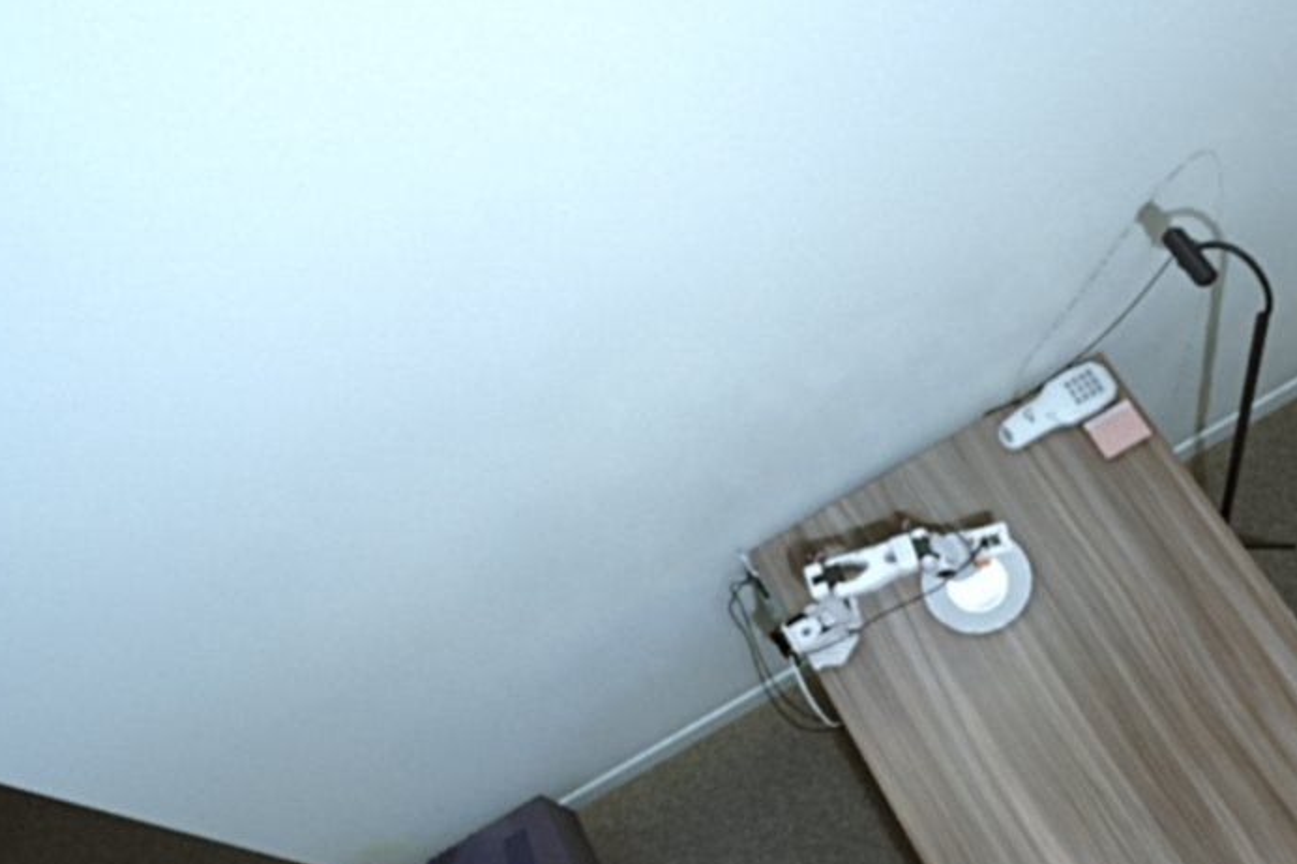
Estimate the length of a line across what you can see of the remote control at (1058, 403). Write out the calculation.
Real size ≈ 20.7 cm
Edges: (999, 433), (1111, 377)
Apparent size = sqrt((1111 - 999)^2 + (433 - 377)^2) = 125 px
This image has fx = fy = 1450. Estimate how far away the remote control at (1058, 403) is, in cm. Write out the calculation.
Depth = focal length * real size / apparent size = 1450 * 20.7 / 125 = 240.1 cm
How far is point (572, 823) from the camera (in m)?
3.015
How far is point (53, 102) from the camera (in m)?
1.145
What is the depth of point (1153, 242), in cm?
223.9
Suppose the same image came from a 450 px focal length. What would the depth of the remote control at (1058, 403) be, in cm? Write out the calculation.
Depth = focal length * real size / apparent size = 450 * 20.7 / 125 = 74.5 cm
